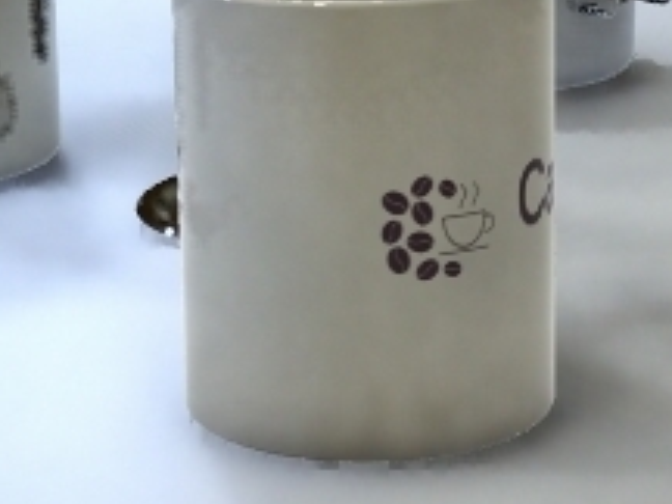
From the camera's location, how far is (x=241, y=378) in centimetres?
51.8

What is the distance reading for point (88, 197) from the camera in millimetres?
721

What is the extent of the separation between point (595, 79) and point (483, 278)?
348 mm

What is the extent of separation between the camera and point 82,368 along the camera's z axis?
57.5 centimetres

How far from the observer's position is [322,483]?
19.83 inches

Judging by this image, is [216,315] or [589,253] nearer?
[216,315]

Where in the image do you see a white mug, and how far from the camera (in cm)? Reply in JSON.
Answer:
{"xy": [306, 294], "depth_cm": 50.4}

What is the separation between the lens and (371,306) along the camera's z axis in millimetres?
503

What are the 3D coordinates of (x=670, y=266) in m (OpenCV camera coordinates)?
(0.087, 0.004, 0.645)

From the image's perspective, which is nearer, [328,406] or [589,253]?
[328,406]

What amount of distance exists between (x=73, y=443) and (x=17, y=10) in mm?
233

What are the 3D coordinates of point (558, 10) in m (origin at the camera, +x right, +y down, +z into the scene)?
(0.075, -0.081, 0.830)

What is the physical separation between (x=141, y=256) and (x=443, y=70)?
0.619 ft

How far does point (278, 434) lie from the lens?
20.29 inches

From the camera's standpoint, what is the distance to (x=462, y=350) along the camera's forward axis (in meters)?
0.51

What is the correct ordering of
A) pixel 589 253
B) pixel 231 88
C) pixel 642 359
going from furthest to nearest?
pixel 589 253, pixel 642 359, pixel 231 88

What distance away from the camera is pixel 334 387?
0.51m

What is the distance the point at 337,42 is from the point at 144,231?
0.681 ft
